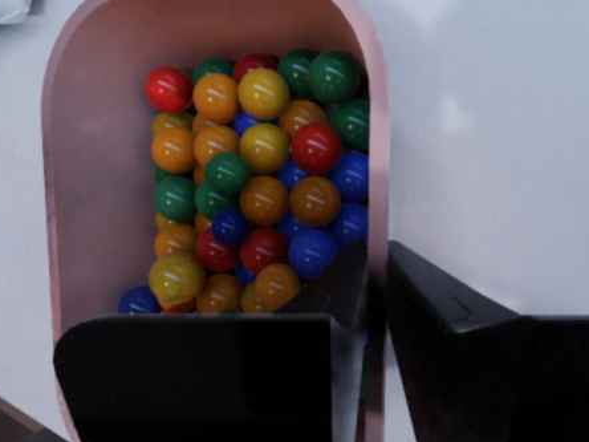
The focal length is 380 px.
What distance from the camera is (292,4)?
0.368 ft

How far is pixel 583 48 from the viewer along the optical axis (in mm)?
128

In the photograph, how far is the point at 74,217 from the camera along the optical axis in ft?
0.479

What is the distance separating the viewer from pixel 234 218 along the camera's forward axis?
13.0 cm

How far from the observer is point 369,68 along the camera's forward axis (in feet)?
0.297

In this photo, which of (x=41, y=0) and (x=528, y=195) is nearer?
(x=528, y=195)

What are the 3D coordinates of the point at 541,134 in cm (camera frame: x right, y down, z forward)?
(9.8, -3.4, 13.9)

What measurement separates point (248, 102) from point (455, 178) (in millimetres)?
90

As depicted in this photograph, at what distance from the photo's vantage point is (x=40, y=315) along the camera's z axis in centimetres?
27.7

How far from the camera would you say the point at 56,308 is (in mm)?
145

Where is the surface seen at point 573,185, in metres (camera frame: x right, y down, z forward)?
(0.110, -0.014, 0.137)

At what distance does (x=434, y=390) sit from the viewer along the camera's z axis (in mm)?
65

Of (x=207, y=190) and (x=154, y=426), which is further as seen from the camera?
(x=207, y=190)

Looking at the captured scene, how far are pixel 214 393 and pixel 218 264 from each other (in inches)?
3.94

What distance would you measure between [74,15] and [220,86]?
0.158 feet

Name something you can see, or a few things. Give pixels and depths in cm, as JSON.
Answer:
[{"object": "yellow bead", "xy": [263, 100], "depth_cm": 12.6}, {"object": "green bead", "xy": [169, 206], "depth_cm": 14.6}, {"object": "orange bead", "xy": [219, 109], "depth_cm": 13.5}, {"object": "red bead", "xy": [170, 94], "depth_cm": 14.7}, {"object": "blue bead", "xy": [234, 222], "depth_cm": 13.0}]
